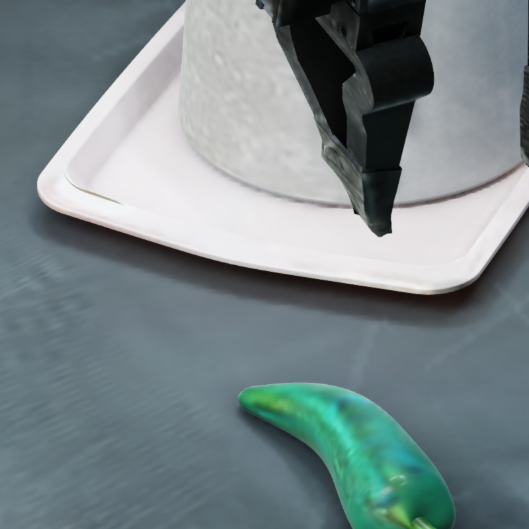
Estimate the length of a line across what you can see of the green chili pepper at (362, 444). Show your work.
True size ≈ 2.4 cm
Edge pixels: (330, 474), (392, 418)
Size in pixels = √((392 − 330)² + (474 − 418)²) = 84 px
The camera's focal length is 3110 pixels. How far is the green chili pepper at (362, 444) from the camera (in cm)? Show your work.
Depth = focal length × true size / size in pixels = 3110 × 2.4 / 84 = 88.9 cm
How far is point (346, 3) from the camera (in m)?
0.768
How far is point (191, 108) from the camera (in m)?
1.026
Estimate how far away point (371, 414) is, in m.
0.866
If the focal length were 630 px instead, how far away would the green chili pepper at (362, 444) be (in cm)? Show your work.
Depth = focal length × true size / size in pixels = 630 × 2.4 / 84 = 18.0 cm
